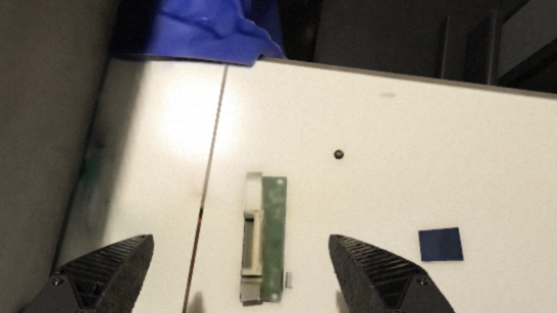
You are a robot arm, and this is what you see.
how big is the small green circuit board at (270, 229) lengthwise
9.2 cm
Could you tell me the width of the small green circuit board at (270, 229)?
3.0 cm
